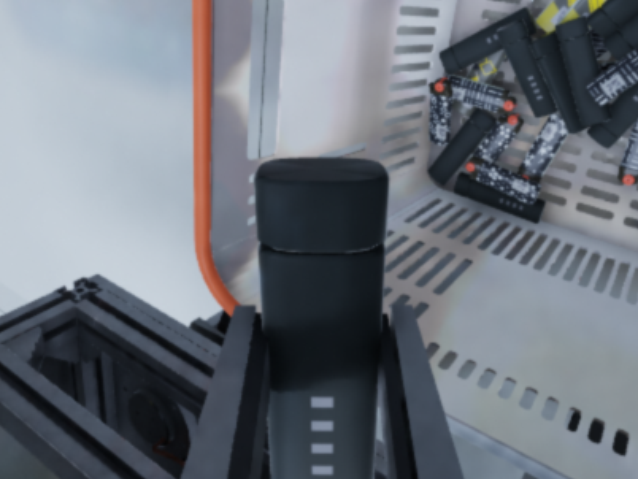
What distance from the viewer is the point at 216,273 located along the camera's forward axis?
0.424 m

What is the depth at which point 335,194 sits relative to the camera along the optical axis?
3.47 inches

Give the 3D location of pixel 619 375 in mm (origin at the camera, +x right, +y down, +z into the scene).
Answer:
(192, 86, 368)

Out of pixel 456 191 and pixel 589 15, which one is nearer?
pixel 589 15

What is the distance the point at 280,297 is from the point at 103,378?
476 millimetres

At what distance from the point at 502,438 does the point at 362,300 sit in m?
0.276

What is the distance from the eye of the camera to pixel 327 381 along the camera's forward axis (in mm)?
106

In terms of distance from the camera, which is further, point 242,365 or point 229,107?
point 229,107

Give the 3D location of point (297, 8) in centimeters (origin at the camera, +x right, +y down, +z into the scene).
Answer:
(-1.4, -15.6, 37.6)

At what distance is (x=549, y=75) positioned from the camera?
430mm

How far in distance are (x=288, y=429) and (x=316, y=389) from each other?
12mm

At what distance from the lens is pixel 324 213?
90 millimetres

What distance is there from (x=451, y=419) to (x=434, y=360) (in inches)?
1.68

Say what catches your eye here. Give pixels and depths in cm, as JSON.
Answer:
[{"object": "white basket", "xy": [527, 324], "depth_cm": 40.5}]

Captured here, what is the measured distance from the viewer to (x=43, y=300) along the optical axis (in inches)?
18.29

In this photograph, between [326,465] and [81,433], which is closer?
[326,465]

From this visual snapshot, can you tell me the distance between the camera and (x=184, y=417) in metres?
0.468

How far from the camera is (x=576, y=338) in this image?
39.3cm
